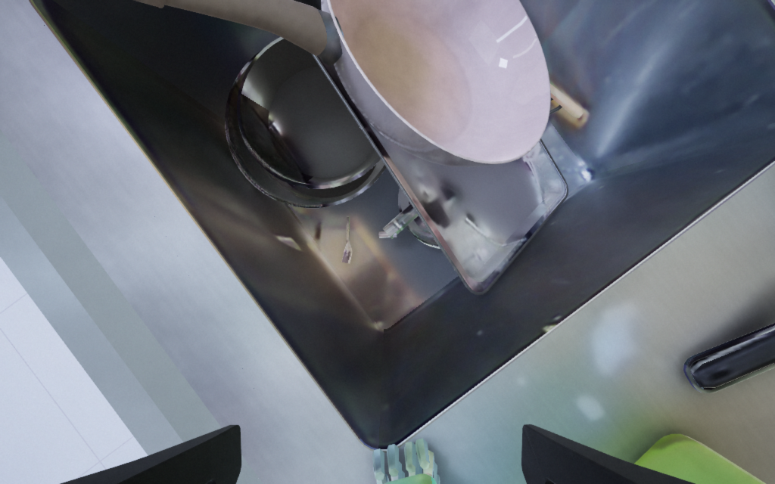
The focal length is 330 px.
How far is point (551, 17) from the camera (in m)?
0.425
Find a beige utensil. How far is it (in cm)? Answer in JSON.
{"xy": [571, 104], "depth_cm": 46.5}
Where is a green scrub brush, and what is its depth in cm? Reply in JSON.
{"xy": [427, 467], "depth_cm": 23.0}
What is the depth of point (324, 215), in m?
0.544
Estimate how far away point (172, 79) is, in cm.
41.0
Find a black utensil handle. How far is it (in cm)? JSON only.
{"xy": [744, 351], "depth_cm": 23.6}
